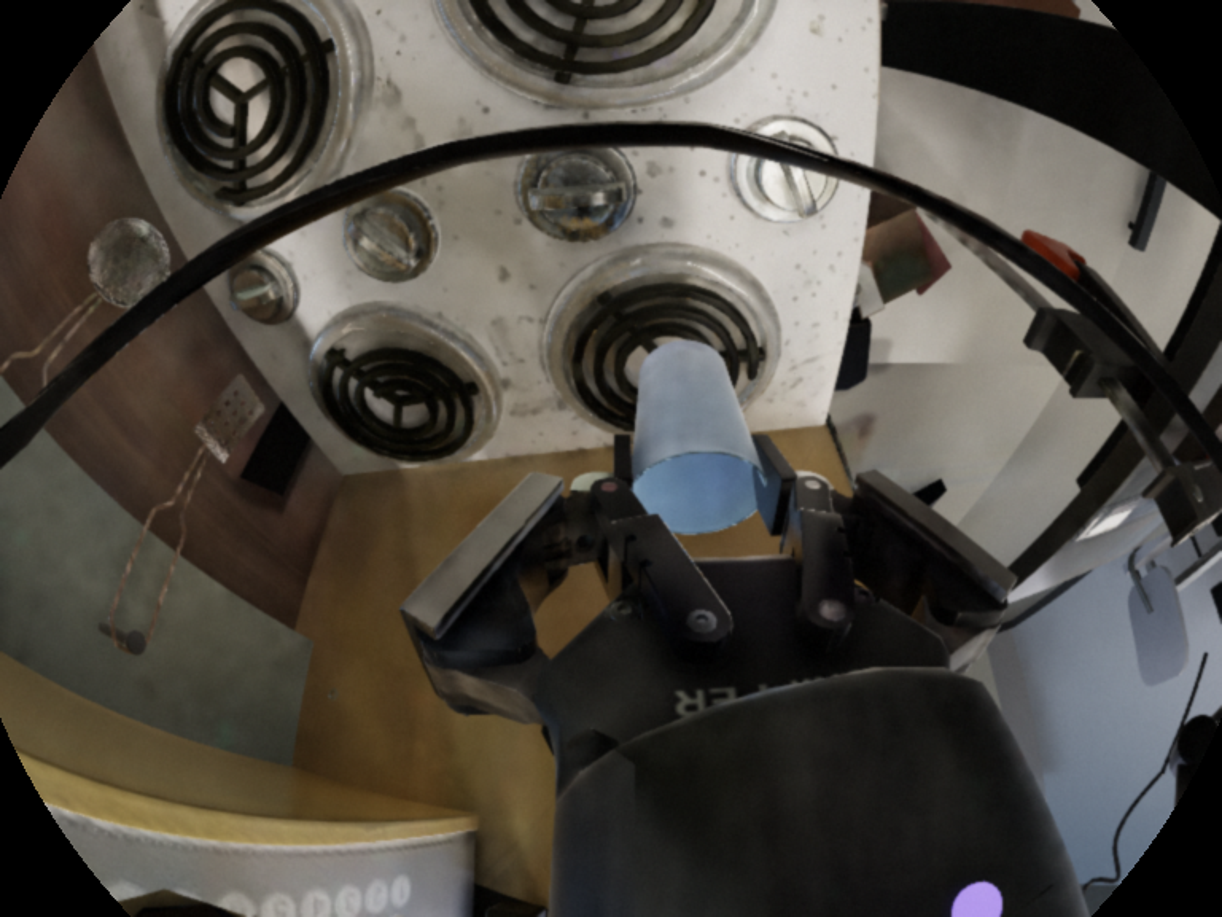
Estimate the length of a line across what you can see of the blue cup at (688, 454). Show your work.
Actual span ≈ 7.6 cm
Opposite edges: (652, 352), (716, 531)
Span in the image = √((716 − 652)² + (531 − 352)²) = 190 px
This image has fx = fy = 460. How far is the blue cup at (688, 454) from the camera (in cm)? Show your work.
Distance = focal length × actual span ÷ span in the image = 460 × 7.6 ÷ 190 = 18.4 cm
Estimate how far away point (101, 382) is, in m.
0.124
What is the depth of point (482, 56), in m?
0.121
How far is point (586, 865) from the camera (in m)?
0.036
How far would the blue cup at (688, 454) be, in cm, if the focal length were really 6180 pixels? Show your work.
Distance = focal length × actual span ÷ span in the image = 6180 × 7.6 ÷ 190 = 247.2 cm
